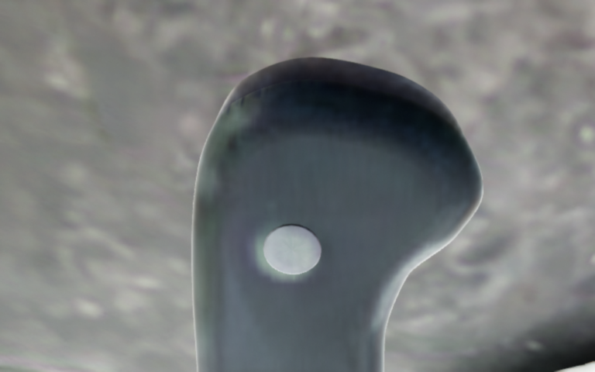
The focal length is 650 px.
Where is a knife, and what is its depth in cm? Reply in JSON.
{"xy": [355, 211], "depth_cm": 7.0}
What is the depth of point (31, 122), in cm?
16.0
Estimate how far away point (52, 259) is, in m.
0.18
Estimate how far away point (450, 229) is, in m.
0.07
